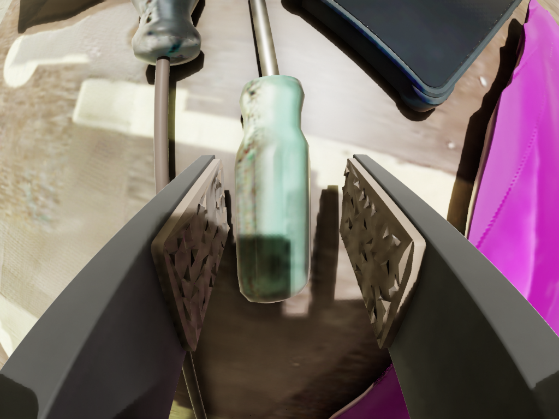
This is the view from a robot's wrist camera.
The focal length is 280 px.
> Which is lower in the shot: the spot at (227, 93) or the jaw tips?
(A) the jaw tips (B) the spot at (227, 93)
(A) the jaw tips
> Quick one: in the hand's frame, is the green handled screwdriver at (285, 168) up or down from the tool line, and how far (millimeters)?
6 mm up
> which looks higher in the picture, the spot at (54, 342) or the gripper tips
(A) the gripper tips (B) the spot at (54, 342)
(A) the gripper tips
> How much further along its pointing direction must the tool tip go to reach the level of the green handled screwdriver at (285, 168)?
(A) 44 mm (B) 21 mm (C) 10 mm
(C) 10 mm
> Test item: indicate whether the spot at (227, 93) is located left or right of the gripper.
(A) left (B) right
(A) left
